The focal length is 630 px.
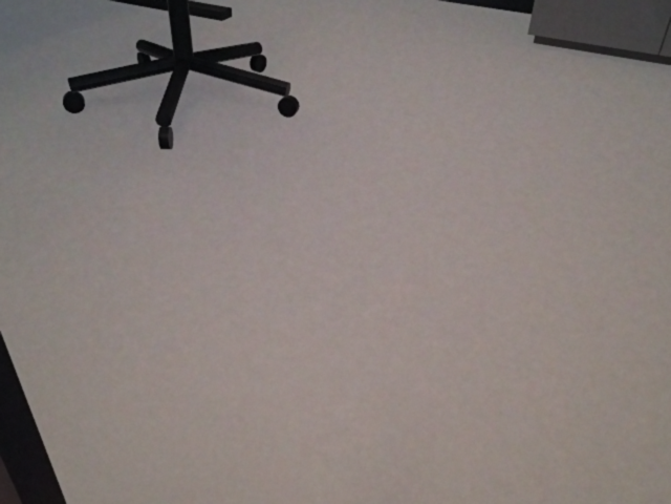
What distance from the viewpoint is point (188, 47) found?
172.6 cm

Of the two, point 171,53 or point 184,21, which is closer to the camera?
point 184,21

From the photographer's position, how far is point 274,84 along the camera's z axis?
1706 mm

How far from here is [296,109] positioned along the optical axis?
1733 mm

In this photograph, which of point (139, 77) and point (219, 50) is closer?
point (139, 77)

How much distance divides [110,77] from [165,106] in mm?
274

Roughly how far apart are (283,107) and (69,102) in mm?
582

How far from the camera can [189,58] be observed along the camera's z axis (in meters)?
1.742

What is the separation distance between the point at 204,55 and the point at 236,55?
12.9 centimetres

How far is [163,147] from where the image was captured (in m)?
1.554

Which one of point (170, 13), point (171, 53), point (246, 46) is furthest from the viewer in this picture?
point (246, 46)

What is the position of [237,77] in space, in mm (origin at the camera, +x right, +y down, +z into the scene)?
(-269, -479, 1724)

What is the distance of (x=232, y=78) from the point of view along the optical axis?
1.729 m

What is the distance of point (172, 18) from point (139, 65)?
159 millimetres

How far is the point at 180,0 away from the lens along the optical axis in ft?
5.413

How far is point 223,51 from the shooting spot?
1.859m

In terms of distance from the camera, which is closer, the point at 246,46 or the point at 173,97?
the point at 173,97

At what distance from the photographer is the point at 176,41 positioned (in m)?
1.709

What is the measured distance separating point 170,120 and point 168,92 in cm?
10.4

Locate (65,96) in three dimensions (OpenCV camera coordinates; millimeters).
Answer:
(-733, -423, 1708)

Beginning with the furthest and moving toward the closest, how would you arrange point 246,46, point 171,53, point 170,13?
point 246,46 → point 171,53 → point 170,13

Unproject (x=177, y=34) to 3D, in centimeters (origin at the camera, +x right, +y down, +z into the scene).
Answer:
(-42.6, -58.7, 169.7)

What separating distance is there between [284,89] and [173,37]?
33.4 cm
